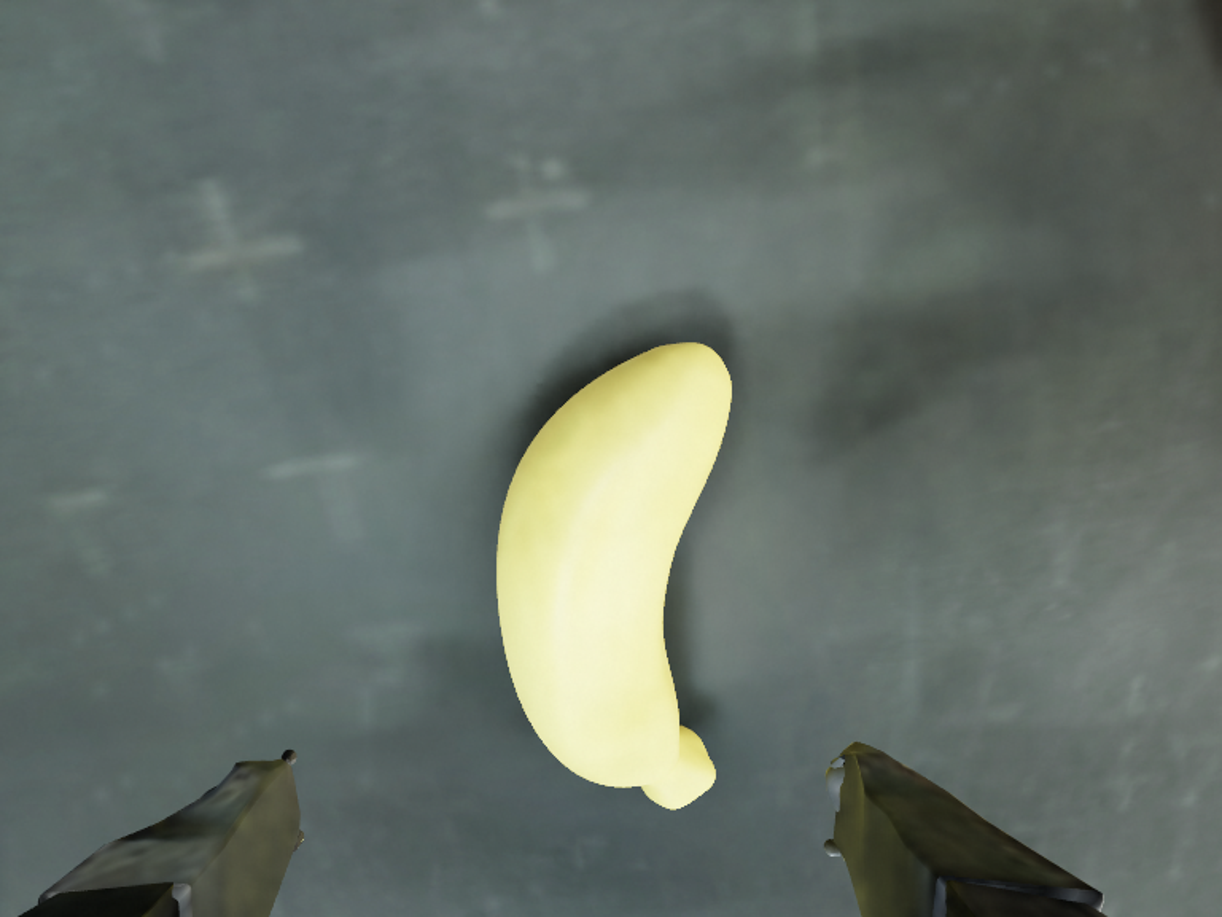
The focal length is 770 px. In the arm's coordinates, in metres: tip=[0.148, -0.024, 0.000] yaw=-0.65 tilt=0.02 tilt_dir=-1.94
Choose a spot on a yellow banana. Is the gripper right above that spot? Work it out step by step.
Yellow banana: at (597, 691)
Going straight down, the gripper lands at: (572, 661)
Error right in the image ≈ 0.004 m
Error up in the image ≈ -0.007 m
Image right, in the arm's axes = (cos(yaw), sin(yaw)) = (cos(-0.65), sin(-0.65)) = (0.796, -0.605)
Image up, in the arm's axes = (-sin(yaw), cos(yaw)) = (0.605, 0.796)
Move = error right × image right + error up × image up = 0.004 × (0.796, -0.605) + (-0.007) × (0.605, 0.796) = (-0.001, -0.008) m
Target = tip + move = (0.148, -0.024) + (-0.001, -0.008) = (0.147, -0.032) m
Length of the move = √((-0.001)² + (-0.008)²) = 0.008 m
Lined up (within 0.02 m)? 0.008 < 0.02, so yes
